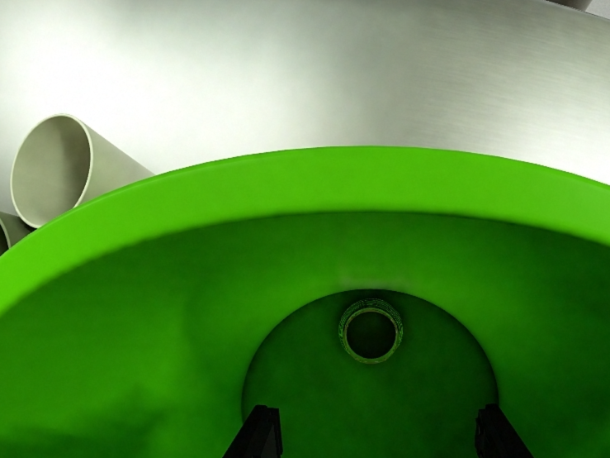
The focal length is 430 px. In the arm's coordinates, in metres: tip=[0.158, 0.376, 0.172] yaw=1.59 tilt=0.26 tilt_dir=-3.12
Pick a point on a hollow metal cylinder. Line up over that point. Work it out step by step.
Hollow metal cylinder: at (358, 307)
Going straight down, the gripper lands at: (372, 335)
Gap right in the picture ≈ -0.012 m
Gap up in the picture ≈ 0.026 m
Picture right, in the arm's axes = (cos(yaw), sin(yaw)) = (cos(1.59), sin(1.59)) = (-0.019, 1.000)
Picture up, in the arm's axes = (-sin(yaw), cos(yaw)) = (-1.000, -0.019)
Move = gap right × picture right + gap up × picture up = -0.012 × (-0.019, 1.000) + 0.026 × (-1.000, -0.019) = (-0.026, -0.012) m
Goal = tip + move = (0.158, 0.376) + (-0.026, -0.012) = (0.132, 0.364) m
Distance to move = √((-0.026)² + (-0.012)²) = 0.029 m
Lined up already (within 0.02 m)? 0.029 ≥ 0.02, so no
